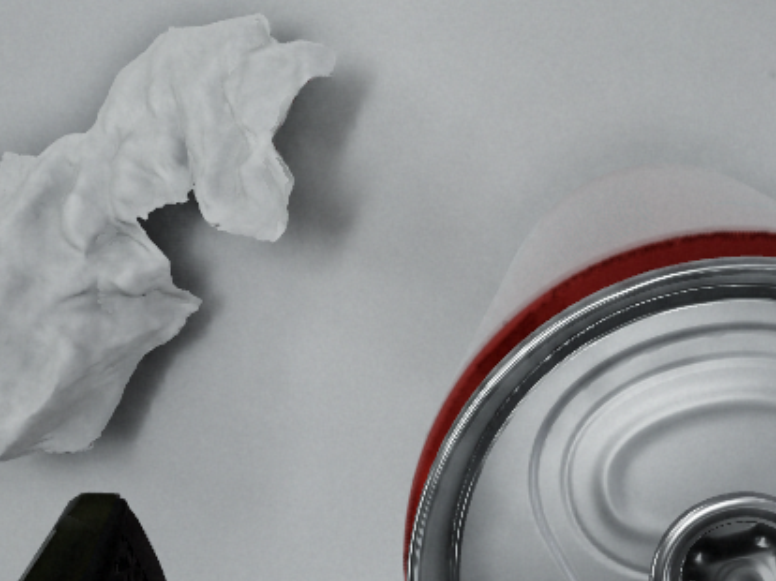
* **forward reach from fingertips to the crumpled white tissue at pixel column 66, row 205:** 11 centimeters
* **the crumpled white tissue at pixel column 66, row 205 left/right from fingers:** left by 9 centimeters
* **fingertips to the spot at column 90, row 300:** 15 centimeters
* **fingertips to the spot at column 338, row 411 along approach axis:** 10 centimeters
* **left/right shift for the spot at column 338, row 411:** left by 5 centimeters
